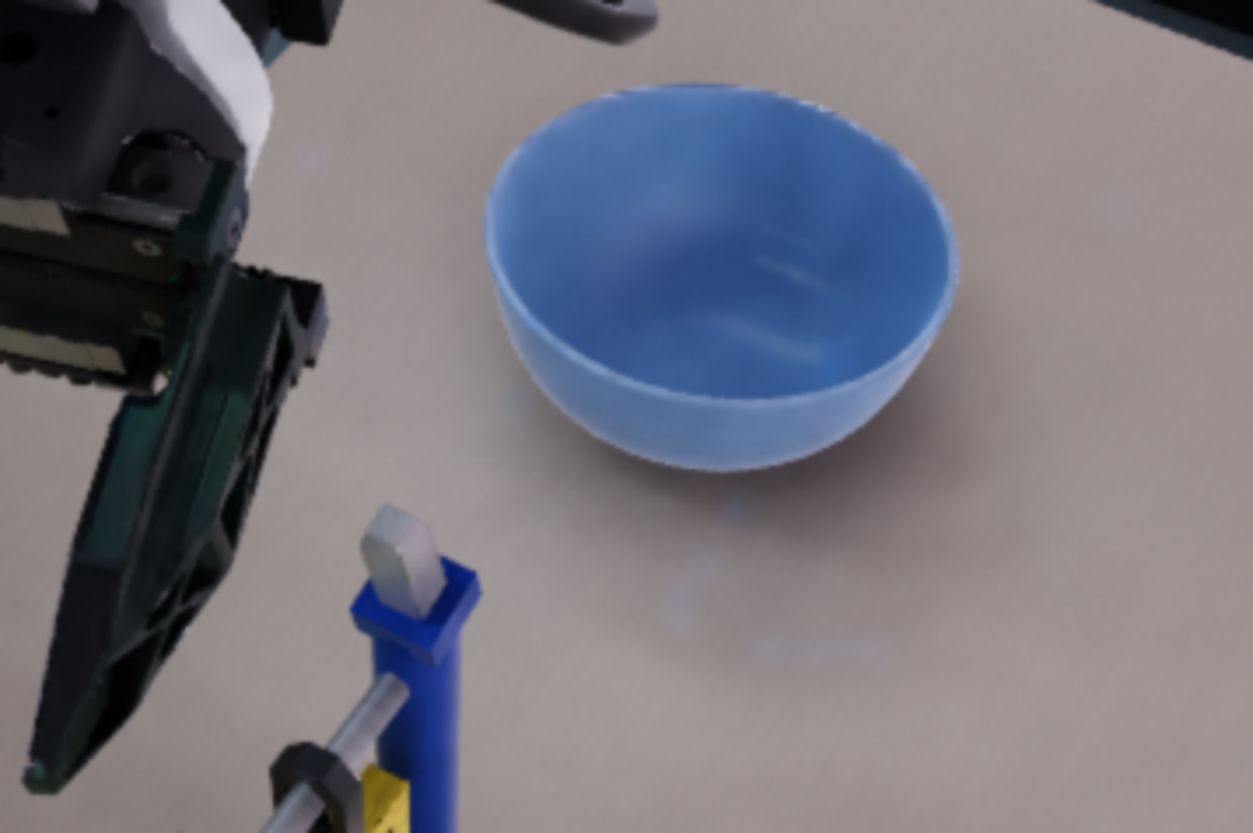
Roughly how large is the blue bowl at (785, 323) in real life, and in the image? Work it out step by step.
Real size ≈ 13.0 cm
Edge pixels: (490, 278), (958, 278)
Apparent size = 958 - 490 = 468 px
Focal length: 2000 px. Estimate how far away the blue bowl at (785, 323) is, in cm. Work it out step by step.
Distance from the camera = focal length × real size / apparent size = 2000 × 13.0 / 468 = 55.6 cm
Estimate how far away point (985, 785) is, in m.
0.521
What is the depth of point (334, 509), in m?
0.562
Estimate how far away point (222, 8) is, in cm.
28.7
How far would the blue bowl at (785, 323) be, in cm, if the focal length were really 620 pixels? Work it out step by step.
Distance from the camera = focal length × real size / apparent size = 620 × 13.0 / 468 = 17.2 cm
